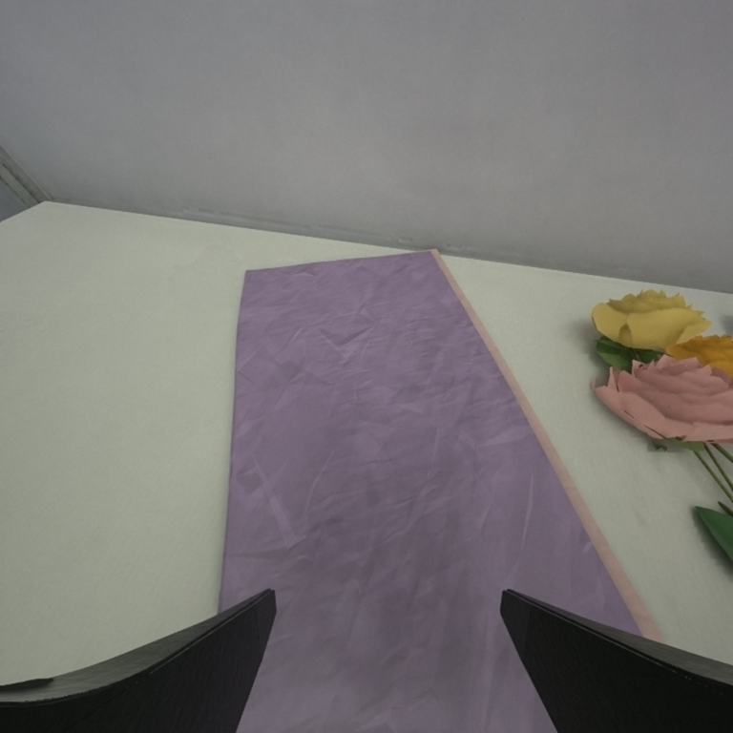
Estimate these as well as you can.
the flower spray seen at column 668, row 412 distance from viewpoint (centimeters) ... 18.4
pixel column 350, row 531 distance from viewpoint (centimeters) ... 16.5
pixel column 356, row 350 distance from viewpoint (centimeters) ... 25.0
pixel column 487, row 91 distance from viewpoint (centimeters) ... 24.8
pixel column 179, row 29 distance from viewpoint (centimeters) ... 26.2
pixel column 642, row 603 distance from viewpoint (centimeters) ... 14.9
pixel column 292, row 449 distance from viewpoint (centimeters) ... 19.5
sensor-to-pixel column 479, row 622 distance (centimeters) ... 14.1
